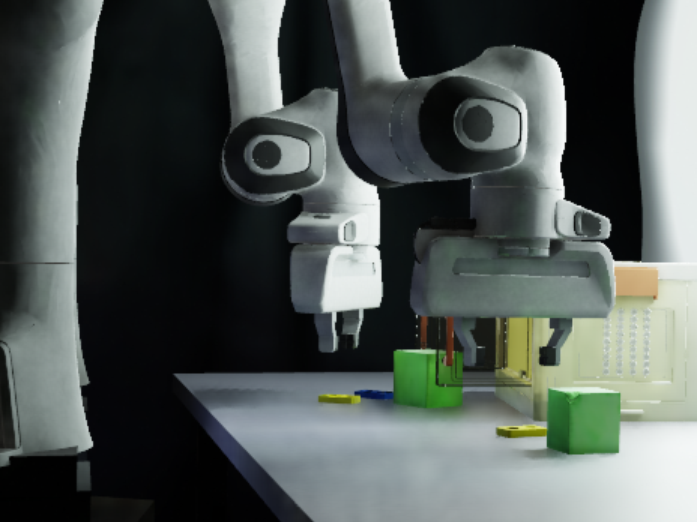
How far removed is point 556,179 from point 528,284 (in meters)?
0.102

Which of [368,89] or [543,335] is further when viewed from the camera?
[543,335]

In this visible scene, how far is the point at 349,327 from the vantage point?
1603 millimetres

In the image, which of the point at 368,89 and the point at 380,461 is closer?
the point at 380,461

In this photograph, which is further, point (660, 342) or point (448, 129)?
point (660, 342)

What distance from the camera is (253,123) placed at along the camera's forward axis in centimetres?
151.5

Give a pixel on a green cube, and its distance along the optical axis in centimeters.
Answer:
(585, 422), 116.9 centimeters

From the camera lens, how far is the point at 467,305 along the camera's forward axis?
48.87 inches

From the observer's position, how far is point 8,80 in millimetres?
960

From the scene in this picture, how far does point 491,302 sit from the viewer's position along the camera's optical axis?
1249 mm

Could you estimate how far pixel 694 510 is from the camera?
2.985 ft

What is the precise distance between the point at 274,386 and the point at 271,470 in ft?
2.236

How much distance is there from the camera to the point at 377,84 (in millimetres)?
1277

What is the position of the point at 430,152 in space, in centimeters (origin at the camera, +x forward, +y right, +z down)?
(118.4, 7.2, -9.5)

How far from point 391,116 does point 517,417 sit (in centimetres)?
39.6

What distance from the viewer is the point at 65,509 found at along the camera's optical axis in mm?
984

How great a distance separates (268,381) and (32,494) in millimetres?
857

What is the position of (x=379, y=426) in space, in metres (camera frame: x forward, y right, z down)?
(1.350, 0.031, 0.165)
